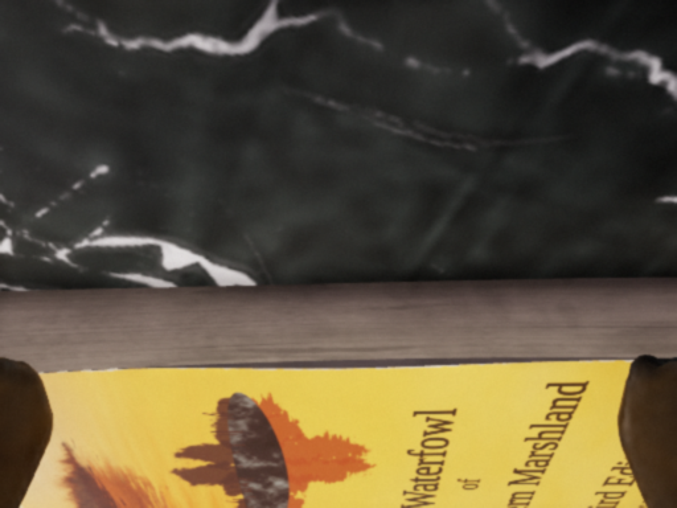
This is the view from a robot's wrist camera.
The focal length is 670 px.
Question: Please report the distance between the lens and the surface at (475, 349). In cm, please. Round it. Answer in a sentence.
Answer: Relative to the camera, the surface at (475, 349) sits at a depth of 12 cm.

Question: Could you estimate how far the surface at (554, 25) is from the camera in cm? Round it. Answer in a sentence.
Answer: The surface at (554, 25) appears at a camera distance of 10 cm.

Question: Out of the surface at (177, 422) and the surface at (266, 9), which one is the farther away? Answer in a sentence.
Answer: From the camera's viewpoint, the farther of the surface at (177, 422) and the surface at (266, 9) is the surface at (177, 422).

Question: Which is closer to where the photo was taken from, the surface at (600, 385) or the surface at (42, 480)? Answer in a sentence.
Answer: Of the surface at (600, 385) and the surface at (42, 480), nearest the camera position is the surface at (600, 385).

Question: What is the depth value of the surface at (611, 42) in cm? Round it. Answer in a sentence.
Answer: In this image, the depth of the surface at (611, 42) is roughly 10 cm.

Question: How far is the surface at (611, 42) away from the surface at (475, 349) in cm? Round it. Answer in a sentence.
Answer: Measured in 3D, the distance from the surface at (611, 42) to the surface at (475, 349) is 6 cm.

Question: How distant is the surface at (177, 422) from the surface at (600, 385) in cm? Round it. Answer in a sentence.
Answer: The distance of the surface at (600, 385) from the surface at (177, 422) is about 8 cm.

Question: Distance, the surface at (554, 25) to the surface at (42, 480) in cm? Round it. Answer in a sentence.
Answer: The Euclidean distance from the surface at (554, 25) to the surface at (42, 480) measures 14 cm.

